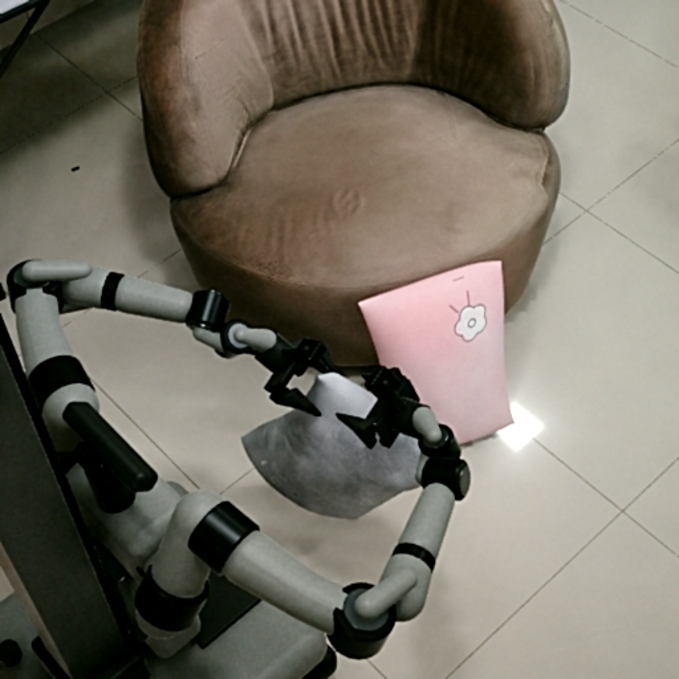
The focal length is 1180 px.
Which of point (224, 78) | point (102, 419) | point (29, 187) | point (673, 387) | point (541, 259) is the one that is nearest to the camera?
point (102, 419)

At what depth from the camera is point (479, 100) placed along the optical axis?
2.58m

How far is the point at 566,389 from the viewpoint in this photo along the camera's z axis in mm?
2601

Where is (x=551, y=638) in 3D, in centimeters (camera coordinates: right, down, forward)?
(40.4, 57.2, 224.9)

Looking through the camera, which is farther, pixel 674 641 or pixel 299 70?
pixel 299 70

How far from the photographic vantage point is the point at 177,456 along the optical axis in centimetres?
251.6

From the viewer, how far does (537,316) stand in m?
2.73

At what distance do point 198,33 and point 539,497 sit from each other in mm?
1173

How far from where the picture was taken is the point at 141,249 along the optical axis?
2.88 metres

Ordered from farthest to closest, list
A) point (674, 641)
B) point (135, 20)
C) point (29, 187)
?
point (135, 20) > point (29, 187) > point (674, 641)

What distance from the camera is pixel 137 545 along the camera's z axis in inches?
66.82

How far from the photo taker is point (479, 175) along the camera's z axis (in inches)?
94.91

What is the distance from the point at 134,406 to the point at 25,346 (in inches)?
31.47

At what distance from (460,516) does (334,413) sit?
570 mm

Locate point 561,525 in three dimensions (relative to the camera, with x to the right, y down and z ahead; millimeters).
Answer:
(452, 379, 2395)

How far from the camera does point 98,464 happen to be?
5.316 ft

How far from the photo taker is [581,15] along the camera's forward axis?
3.40m

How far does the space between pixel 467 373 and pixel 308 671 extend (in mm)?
666

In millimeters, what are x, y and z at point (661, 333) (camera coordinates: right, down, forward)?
(735, -14, 2689)

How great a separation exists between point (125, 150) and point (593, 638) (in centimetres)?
172.3

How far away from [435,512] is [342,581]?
66.9 centimetres

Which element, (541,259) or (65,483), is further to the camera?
(541,259)

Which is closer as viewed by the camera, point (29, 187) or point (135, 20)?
point (29, 187)
